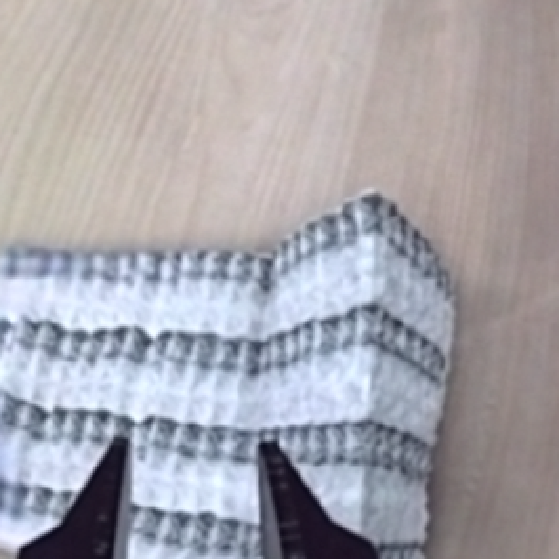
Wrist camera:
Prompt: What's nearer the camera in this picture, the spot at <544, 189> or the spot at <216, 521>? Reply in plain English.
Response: I'd say the spot at <216, 521>.

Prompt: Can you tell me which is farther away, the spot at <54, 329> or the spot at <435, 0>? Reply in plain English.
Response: The spot at <435, 0> sits farther back.

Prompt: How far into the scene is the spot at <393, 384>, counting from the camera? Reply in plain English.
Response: 0.189 m or so.

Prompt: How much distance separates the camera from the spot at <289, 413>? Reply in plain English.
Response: The depth is 0.210 m.

